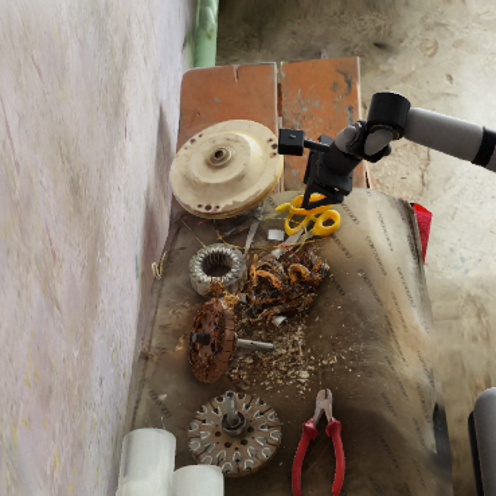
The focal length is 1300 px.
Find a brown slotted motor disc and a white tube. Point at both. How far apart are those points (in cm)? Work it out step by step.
Brown slotted motor disc: at (230, 414), depth ~ 186.9 cm
White tube: at (137, 472), depth ~ 183.4 cm
Gap in the image plane ~ 14.7 cm
Depth gap = 186.9 - 183.4 = 3.5 cm
Total distance = sqrt(gap in the image plane**2 + depth gap**2) = sqrt(14.7**2 + 3.5**2) = 15.1 cm
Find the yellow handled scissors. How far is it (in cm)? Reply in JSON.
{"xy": [291, 241], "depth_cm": 220.3}
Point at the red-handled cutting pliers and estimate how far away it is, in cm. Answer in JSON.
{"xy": [334, 430], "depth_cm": 192.7}
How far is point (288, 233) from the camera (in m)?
2.22
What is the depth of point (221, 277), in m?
2.17
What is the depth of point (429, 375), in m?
2.12
